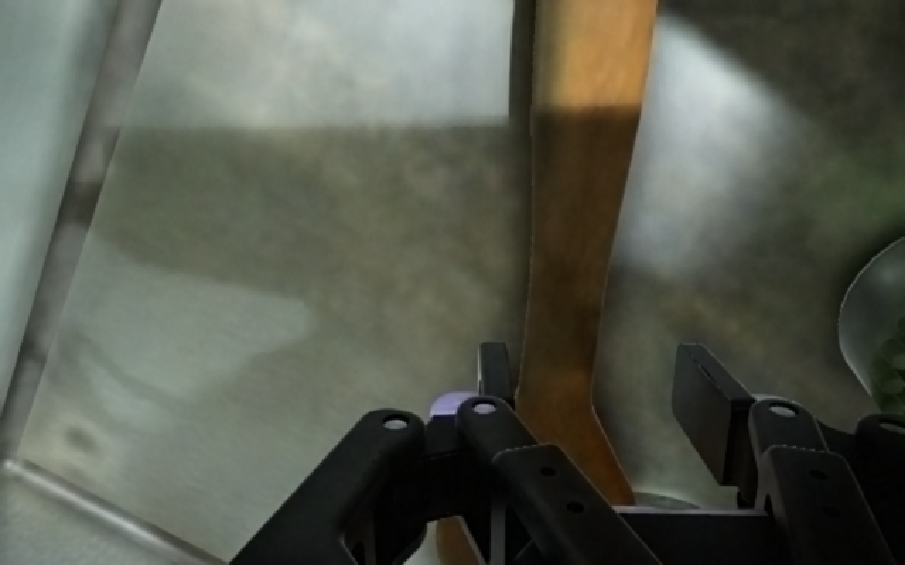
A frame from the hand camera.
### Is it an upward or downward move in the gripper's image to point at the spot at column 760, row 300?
up

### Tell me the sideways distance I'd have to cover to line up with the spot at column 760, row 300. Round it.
right 2 inches

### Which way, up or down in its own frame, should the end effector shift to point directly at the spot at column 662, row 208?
up

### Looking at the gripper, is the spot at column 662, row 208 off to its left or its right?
right

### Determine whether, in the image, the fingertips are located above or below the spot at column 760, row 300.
below

